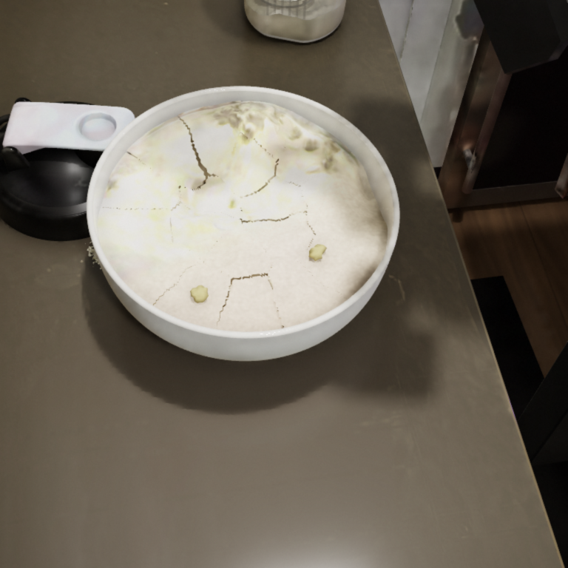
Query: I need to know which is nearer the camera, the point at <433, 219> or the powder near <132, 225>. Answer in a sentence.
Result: Between the point at <433, 219> and the powder near <132, 225>, the lens is nearest to the powder near <132, 225>.
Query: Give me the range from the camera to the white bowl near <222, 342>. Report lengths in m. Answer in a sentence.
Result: The white bowl near <222, 342> is at a depth of 0.442 m.
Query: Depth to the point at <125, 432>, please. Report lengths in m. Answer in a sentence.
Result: The camera sees the point at <125, 432> at a depth of 0.480 m.
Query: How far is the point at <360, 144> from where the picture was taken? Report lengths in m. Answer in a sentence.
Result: Relative to the camera, the point at <360, 144> sits at a depth of 0.511 m.
